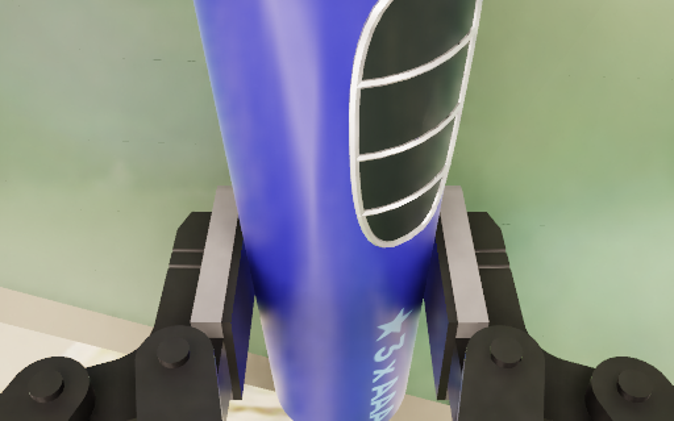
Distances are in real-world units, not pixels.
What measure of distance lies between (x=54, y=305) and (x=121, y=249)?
0.032 metres

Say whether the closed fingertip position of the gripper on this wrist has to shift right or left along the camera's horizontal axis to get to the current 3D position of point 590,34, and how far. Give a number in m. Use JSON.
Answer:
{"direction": "right", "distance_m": 0.053}

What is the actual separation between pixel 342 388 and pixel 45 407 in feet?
0.208

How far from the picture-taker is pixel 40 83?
0.171 meters

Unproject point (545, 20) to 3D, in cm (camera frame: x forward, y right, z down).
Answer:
(15.9, 4.3, -4.0)

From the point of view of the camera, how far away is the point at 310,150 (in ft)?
0.335

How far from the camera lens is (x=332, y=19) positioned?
0.085 metres

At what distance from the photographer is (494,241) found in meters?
0.144

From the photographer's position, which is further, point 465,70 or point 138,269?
point 138,269

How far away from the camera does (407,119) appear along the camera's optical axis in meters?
0.100

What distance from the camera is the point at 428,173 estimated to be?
113 millimetres

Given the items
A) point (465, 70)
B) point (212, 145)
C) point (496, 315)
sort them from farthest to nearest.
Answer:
point (212, 145)
point (496, 315)
point (465, 70)

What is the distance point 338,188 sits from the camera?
10.8 centimetres

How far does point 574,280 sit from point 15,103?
0.151 m

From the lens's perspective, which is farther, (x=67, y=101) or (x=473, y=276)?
(x=67, y=101)

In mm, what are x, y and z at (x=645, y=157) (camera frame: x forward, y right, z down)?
(183, 74, -13)

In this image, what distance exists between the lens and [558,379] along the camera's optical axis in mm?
121

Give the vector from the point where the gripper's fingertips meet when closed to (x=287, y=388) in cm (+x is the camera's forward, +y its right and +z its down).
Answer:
(1.2, -1.1, 3.3)

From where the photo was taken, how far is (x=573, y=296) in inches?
8.55

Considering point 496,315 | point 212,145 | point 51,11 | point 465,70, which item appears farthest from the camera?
point 212,145

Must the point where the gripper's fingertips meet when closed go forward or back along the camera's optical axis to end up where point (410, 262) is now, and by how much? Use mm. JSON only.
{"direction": "back", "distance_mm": 25}

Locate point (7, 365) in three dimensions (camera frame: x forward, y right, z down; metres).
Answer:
(0.222, -0.095, 0.045)

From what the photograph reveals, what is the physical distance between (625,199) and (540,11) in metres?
0.060

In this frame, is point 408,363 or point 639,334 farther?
point 639,334

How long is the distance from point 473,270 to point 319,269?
0.092 ft

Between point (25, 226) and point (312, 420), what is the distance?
0.092 meters

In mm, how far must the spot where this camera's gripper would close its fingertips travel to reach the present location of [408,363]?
34
